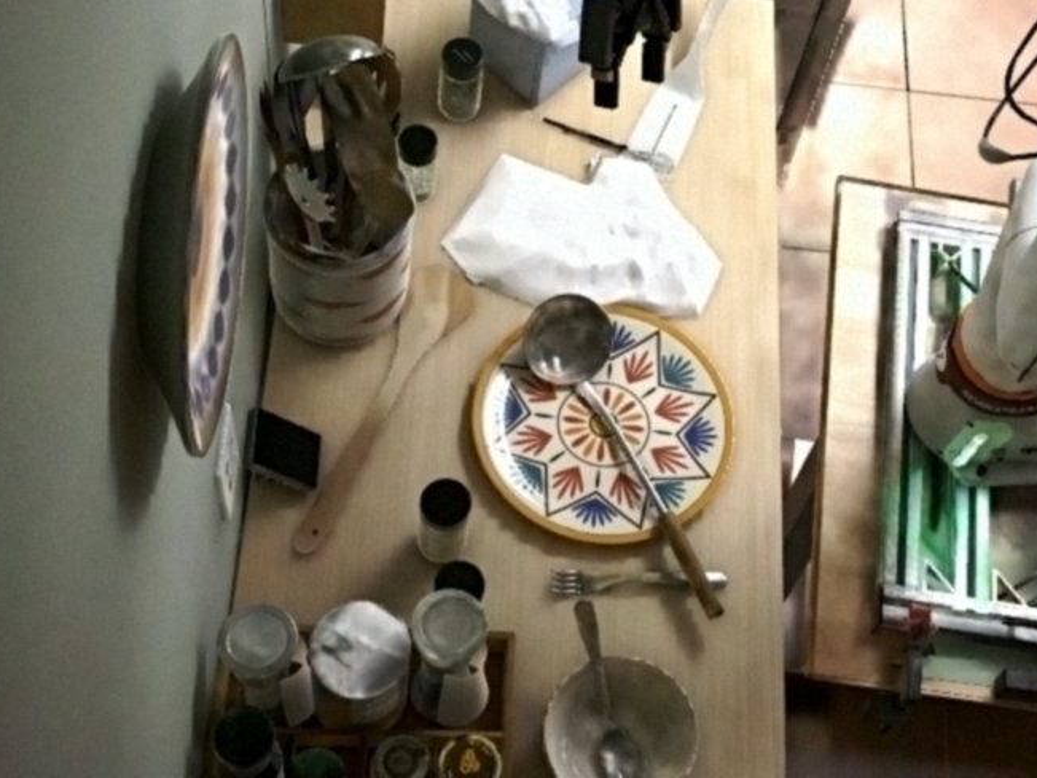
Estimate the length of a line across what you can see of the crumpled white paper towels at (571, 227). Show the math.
Real size: about 26.5 cm
Edges: (459, 217), (703, 240)
Size in the image = sqrt((703 - 459)^2 + (240 - 217)^2) = 245 px
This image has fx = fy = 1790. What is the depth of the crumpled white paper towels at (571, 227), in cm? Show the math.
Depth = focal length * real size / size in the image = 1790 * 26.5 / 245 = 193.6 cm
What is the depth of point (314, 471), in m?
1.749
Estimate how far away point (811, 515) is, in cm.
225.3
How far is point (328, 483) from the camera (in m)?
1.758
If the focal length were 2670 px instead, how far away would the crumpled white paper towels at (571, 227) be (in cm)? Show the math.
Depth = focal length * real size / size in the image = 2670 * 26.5 / 245 = 288.8 cm
